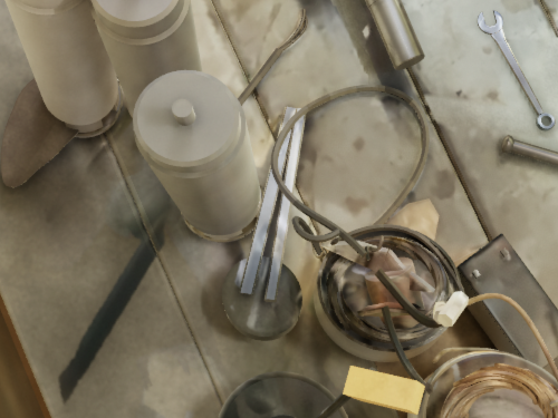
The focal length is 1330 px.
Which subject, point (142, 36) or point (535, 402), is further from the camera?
point (535, 402)

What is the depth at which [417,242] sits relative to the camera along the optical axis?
4.960 ft

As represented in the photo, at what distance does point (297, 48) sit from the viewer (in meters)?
1.652

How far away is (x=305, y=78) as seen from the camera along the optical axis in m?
1.644

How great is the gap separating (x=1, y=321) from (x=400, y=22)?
1109mm

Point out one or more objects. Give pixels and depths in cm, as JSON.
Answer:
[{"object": "metal strip", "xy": [262, 234], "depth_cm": 156.1}, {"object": "grey cable", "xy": [298, 221], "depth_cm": 147.5}, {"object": "tall cylinder", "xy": [205, 119], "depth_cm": 110.5}]

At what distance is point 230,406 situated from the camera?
1.479 metres

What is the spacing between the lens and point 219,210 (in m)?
1.348

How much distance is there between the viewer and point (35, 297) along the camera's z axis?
1590 millimetres

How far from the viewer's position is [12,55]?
1.646 meters

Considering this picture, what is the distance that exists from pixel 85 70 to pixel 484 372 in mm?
520

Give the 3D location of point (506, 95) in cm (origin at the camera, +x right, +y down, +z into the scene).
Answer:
(28.2, -14.2, 164.3)

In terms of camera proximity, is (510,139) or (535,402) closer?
(535,402)

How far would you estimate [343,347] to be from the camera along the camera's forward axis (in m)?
1.565

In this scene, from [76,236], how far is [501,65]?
0.566 meters

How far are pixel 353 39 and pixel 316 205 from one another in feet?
0.711

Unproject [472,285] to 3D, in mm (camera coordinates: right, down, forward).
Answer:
(219, 87, 1496)

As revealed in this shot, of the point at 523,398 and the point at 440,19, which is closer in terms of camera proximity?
the point at 523,398
